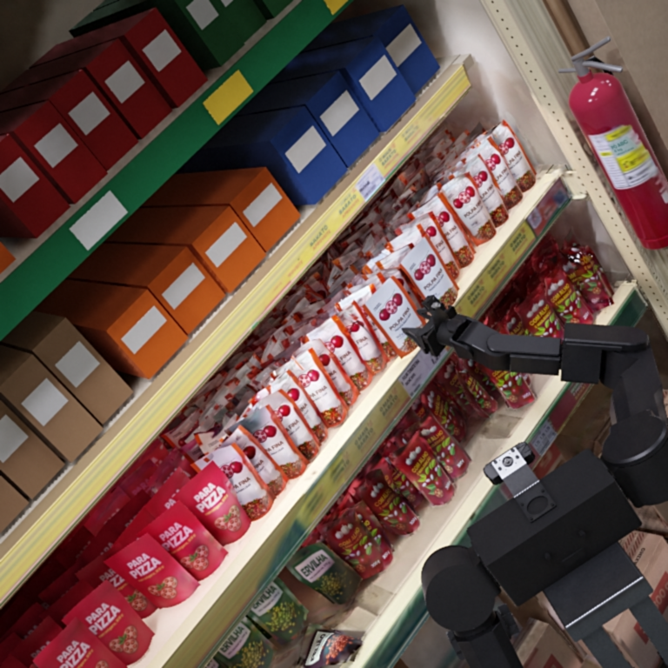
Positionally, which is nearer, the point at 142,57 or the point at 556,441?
the point at 142,57

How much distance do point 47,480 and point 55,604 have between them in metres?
0.259

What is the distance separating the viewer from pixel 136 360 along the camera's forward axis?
2130 millimetres

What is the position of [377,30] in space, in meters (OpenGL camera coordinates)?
(0.102, 0.709, -2.431)

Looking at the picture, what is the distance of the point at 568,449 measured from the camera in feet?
9.853

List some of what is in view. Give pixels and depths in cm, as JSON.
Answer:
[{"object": "standing red sachet", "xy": [404, 516], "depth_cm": 249.3}, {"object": "red fire extinguisher", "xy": [597, 103], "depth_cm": 232.8}, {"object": "red pouch", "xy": [135, 565], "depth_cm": 211.7}, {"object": "standing white sachet", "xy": [270, 427], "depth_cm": 221.9}]

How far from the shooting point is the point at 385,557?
2469 millimetres

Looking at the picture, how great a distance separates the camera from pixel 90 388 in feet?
6.865

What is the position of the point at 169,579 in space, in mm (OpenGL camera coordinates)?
(-337, -503, -2133)

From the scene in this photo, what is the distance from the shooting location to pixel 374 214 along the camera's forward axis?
2.657 m

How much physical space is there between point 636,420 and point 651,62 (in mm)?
1045

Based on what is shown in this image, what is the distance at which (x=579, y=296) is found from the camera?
2704 mm

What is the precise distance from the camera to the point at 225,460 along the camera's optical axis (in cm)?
220.0

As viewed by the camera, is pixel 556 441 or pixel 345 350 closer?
pixel 345 350

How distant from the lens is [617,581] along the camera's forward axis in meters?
1.723

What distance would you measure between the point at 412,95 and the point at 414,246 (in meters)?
0.374

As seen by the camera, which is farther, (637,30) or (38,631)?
(637,30)

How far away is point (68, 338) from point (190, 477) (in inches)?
17.79
